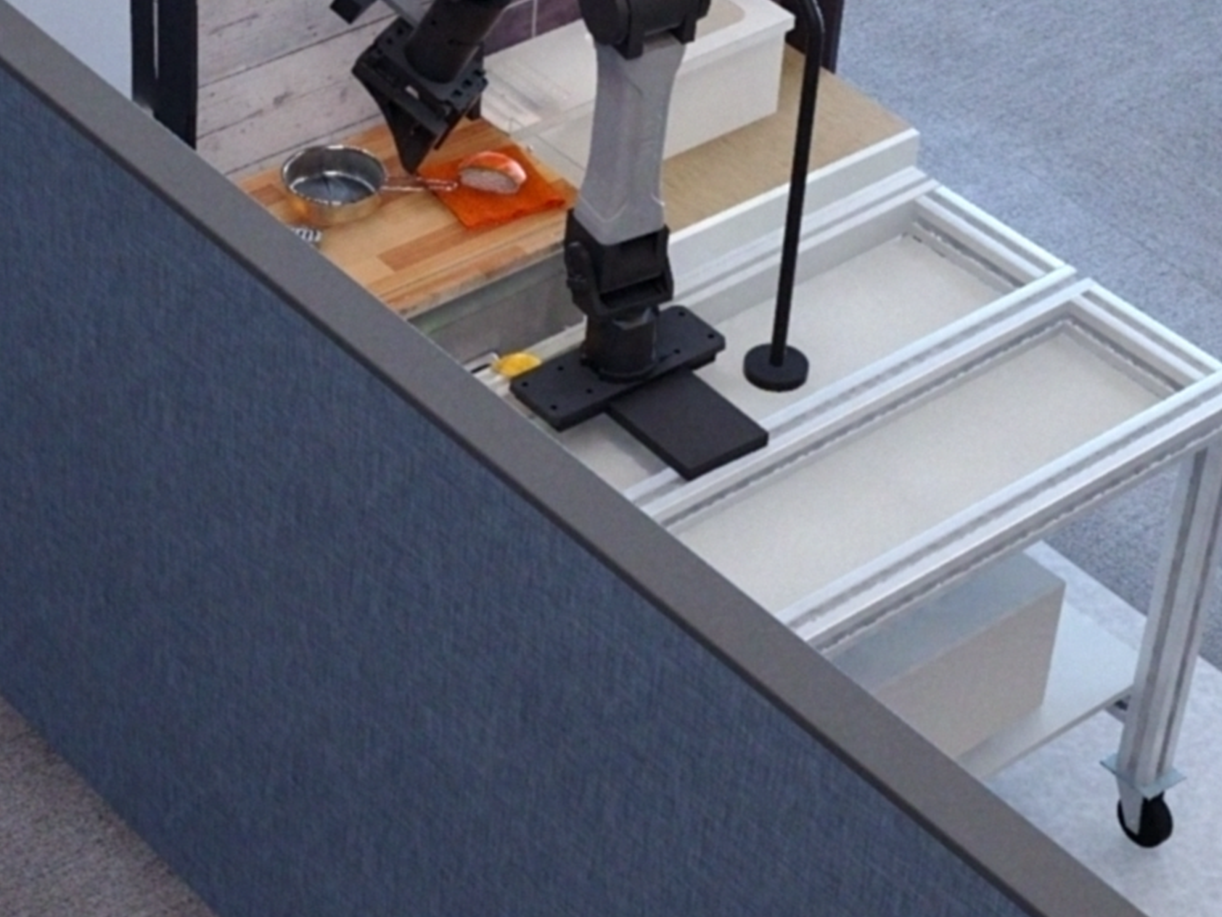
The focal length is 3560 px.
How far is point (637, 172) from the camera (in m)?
2.993
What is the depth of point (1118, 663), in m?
3.445
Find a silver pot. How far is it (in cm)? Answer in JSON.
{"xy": [319, 195], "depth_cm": 335.7}
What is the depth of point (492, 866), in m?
2.928
